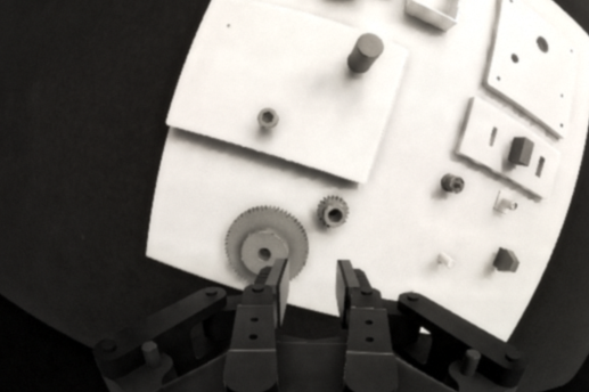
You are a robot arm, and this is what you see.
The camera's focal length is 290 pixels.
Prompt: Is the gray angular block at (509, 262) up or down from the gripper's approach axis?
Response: Down

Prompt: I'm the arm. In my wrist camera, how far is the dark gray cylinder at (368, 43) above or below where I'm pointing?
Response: Up 0.131 m

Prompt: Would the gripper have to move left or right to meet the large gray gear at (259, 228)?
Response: Left

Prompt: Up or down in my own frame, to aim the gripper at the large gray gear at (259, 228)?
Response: Up

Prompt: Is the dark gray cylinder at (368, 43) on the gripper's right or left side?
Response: Right

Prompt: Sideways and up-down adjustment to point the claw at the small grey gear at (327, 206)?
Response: Right 0.010 m, up 0.031 m

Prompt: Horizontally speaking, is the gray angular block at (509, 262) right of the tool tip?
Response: Yes

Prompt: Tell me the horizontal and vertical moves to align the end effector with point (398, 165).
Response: Right 0.064 m, up 0.059 m

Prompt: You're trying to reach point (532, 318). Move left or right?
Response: Right

